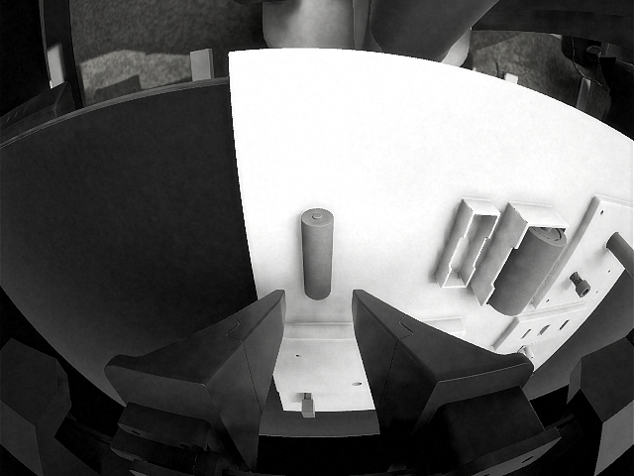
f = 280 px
[request] Could you tell me whether the grey cylinder @ column 314, row 220 would fit into a gap 4 cm wide? Return a boolean.
[reply] true
[request] What is the depth value of the large grey cylinder @ column 545, row 247? [centimetres]
[reply] roughly 11.0 cm
[request] how far between the large grey cylinder @ column 545, row 247 and the grey cylinder @ column 314, row 220
[centimetres]
[reply] roughly 12.0 cm
